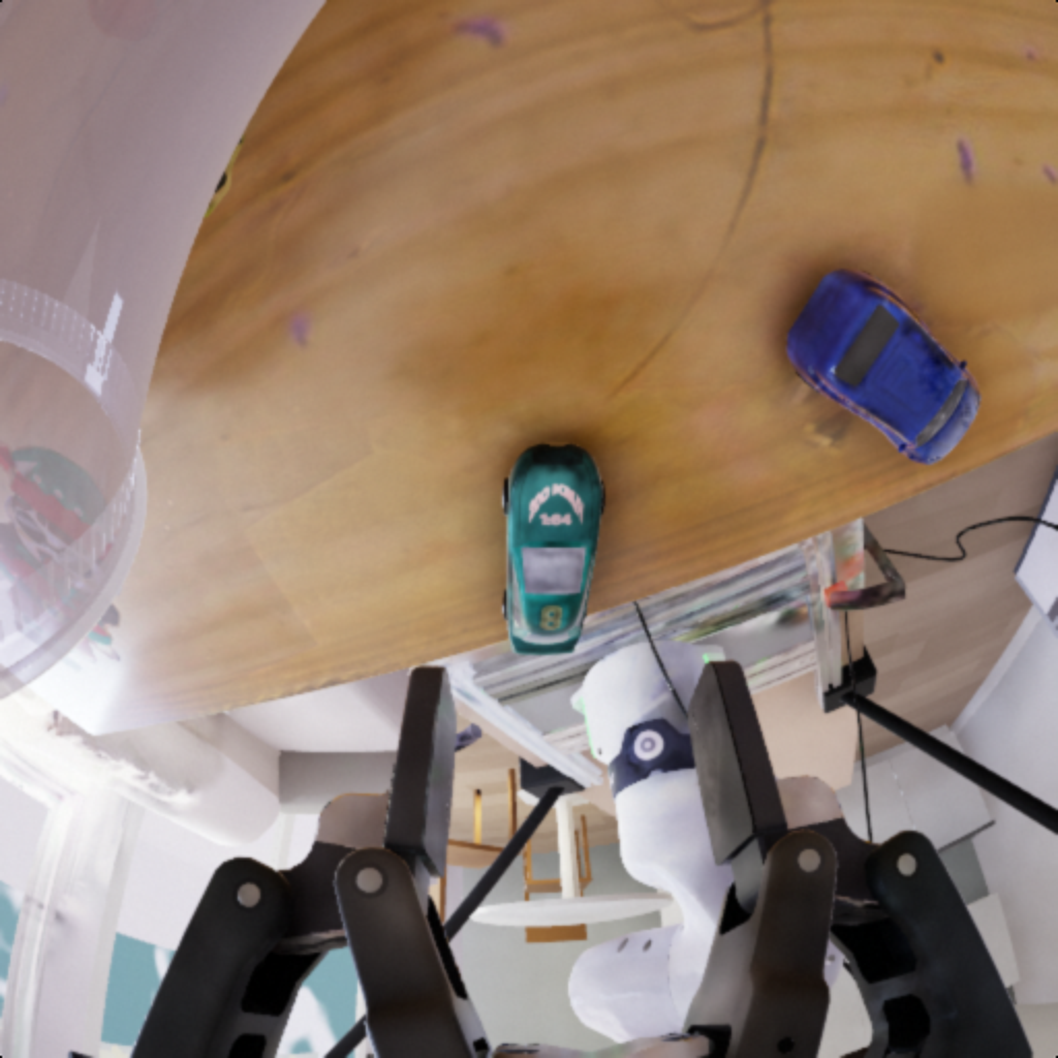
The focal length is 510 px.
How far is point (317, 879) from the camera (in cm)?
6.3
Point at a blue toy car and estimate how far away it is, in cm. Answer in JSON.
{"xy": [932, 403], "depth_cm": 9.2}
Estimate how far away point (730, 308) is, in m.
0.103
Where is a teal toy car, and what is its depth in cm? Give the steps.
Position in the image: (542, 612)
Edge pixels: (506, 548), (596, 548)
Span in the image = 596 - 506 = 90 px
Physical span ≈ 2.3 cm
Distance = focal length · physical span / span in the image = 510 · 2.3 / 90 = 13.0 cm
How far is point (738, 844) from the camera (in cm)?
7.1
